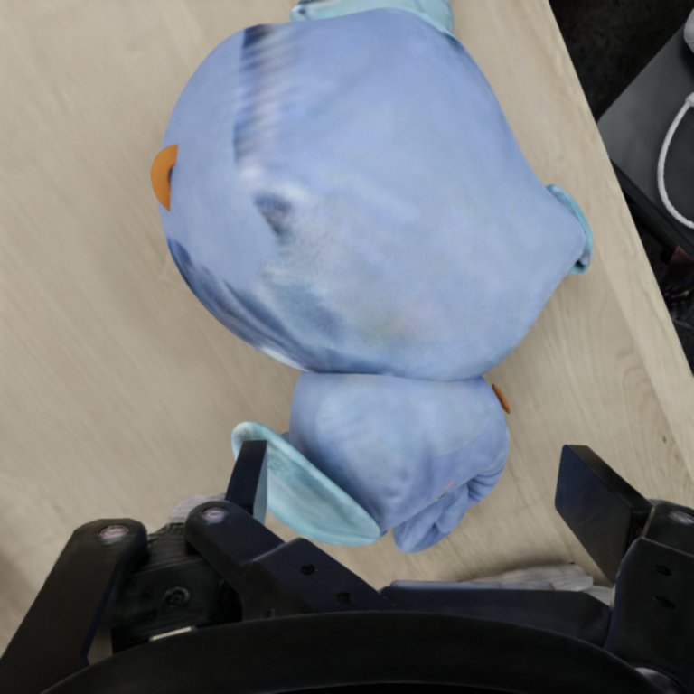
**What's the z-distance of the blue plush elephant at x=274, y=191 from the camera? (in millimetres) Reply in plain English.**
The distance from the camera to the blue plush elephant at x=274, y=191 is 154 mm.

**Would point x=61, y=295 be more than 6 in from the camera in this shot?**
yes

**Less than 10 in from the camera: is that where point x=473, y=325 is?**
yes

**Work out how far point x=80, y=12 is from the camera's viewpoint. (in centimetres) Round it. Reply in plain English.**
The depth of point x=80, y=12 is 25 cm.

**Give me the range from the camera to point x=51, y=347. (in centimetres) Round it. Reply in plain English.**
The range from the camera to point x=51, y=347 is 29 cm.

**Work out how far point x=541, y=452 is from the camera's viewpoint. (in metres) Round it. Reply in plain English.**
Measured from the camera, point x=541, y=452 is 0.32 m away.

